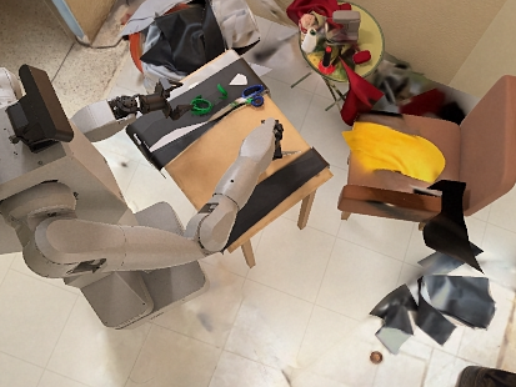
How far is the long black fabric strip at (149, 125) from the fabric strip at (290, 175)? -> 1.9 feet
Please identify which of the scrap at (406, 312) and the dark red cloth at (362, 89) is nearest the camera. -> the dark red cloth
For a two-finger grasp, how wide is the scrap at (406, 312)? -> 0.8 feet
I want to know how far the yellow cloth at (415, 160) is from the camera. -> 7.6 feet
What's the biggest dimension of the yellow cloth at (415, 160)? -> 1.7 feet
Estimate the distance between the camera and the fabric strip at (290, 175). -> 6.0 feet
